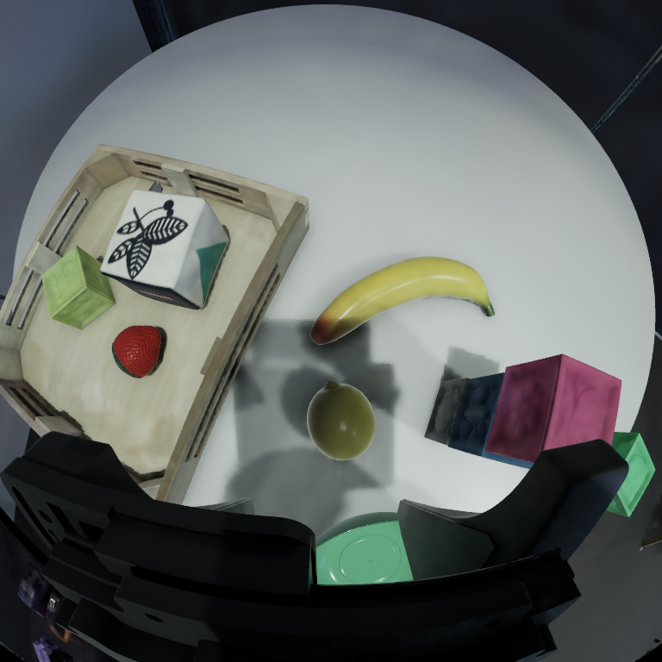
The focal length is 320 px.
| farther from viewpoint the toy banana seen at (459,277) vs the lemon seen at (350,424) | toy banana |
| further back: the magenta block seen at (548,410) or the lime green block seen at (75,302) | lime green block |
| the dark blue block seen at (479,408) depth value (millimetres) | 195 |
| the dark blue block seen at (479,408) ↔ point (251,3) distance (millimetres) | 1182 |
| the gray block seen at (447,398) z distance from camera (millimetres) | 253 |
